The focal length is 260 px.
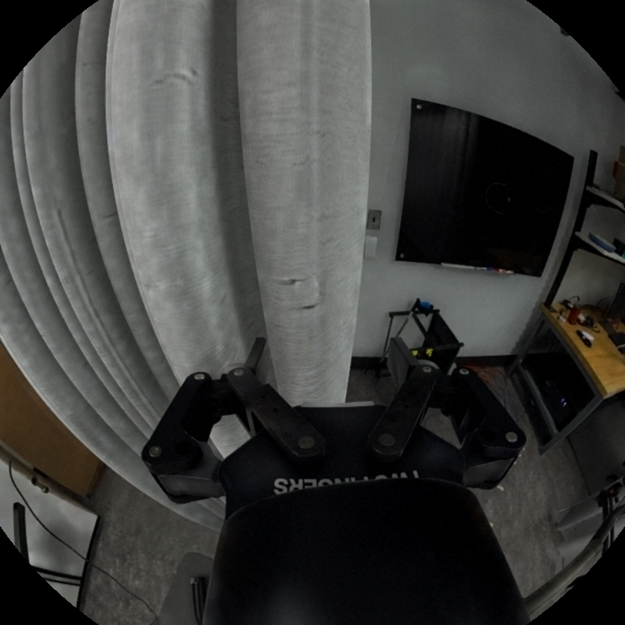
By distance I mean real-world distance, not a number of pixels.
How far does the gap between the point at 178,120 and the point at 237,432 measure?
27.4cm

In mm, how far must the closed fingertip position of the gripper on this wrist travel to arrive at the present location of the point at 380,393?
1842

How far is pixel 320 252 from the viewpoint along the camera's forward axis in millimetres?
183

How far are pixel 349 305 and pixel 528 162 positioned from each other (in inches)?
63.73

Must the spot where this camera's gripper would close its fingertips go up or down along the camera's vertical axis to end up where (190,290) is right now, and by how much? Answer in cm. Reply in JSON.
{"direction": "up", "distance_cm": 3.5}

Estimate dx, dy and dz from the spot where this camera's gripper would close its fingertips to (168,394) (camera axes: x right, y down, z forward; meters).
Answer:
(-0.229, 0.103, 0.166)

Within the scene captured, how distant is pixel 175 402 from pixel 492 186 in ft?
5.289

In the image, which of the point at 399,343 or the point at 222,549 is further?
the point at 399,343

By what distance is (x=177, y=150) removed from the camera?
110 mm

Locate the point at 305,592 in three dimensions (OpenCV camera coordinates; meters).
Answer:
(-0.001, 0.041, 0.022)

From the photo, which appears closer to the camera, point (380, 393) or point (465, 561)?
point (465, 561)

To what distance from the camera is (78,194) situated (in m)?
0.176

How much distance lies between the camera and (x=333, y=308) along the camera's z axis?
22.5 cm

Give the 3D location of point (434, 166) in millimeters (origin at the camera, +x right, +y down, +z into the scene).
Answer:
(608, -729, 1064)

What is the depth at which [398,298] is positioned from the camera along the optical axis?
160.3 cm

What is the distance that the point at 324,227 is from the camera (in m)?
0.173

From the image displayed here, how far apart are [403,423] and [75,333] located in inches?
15.27

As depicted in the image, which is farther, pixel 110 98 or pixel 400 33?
pixel 400 33

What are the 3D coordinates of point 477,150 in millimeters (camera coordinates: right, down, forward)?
(850, -833, 975)

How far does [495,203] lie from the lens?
113.2 cm

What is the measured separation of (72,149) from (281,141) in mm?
241

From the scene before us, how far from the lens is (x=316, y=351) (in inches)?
9.49

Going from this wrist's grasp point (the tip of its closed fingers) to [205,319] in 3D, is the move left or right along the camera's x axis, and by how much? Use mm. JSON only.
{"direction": "left", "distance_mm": 86}

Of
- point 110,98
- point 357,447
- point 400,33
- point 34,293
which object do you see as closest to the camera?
point 357,447

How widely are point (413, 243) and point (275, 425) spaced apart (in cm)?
143.7

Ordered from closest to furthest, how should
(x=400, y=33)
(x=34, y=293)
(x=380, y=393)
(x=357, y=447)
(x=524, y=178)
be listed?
(x=357, y=447) → (x=34, y=293) → (x=400, y=33) → (x=524, y=178) → (x=380, y=393)

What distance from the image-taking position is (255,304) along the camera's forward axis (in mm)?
331
